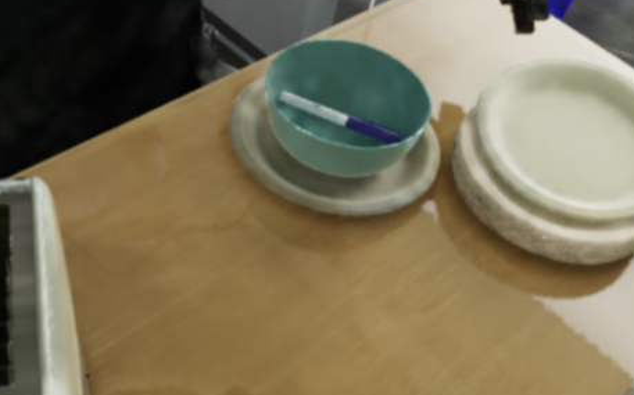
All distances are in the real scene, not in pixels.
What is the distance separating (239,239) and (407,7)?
1.545ft

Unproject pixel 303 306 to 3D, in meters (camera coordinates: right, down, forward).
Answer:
(-0.012, 0.098, 0.796)

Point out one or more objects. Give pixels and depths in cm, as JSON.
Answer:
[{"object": "marker", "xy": [304, 106], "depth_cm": 92.7}, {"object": "plate", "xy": [573, 119], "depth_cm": 97.6}]

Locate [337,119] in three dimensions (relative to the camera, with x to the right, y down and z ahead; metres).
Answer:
(0.021, -0.080, 0.923)

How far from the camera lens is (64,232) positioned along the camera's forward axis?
80.4cm

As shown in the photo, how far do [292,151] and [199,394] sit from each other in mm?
270

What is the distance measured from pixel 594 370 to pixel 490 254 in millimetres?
150

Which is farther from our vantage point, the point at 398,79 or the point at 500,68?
the point at 500,68

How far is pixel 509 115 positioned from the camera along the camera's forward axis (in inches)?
38.19

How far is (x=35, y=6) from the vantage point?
908 mm

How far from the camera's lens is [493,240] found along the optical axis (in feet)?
2.943

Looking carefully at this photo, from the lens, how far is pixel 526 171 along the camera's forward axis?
0.926 m

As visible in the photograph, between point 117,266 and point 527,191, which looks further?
point 527,191

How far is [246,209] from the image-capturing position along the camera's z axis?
0.864 m

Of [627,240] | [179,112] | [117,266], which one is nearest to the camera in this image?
[117,266]

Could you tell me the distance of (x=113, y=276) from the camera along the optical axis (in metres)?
0.780

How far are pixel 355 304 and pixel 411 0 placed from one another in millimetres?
516

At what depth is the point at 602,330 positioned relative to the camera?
2.760ft
